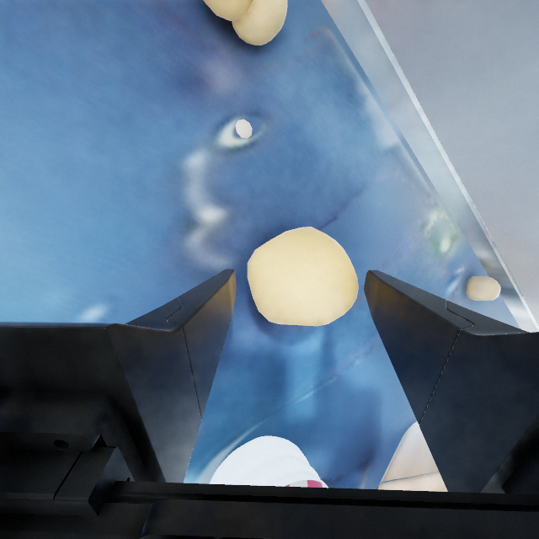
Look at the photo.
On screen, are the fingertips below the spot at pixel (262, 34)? yes
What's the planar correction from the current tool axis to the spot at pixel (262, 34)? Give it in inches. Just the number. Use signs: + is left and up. 0.7, 3.9
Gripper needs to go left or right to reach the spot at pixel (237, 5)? left
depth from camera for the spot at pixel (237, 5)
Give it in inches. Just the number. 3.9
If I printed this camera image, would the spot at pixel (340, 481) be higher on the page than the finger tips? no
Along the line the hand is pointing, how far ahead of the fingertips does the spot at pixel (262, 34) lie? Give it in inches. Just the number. 1.9
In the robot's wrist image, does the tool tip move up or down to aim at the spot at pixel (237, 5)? up
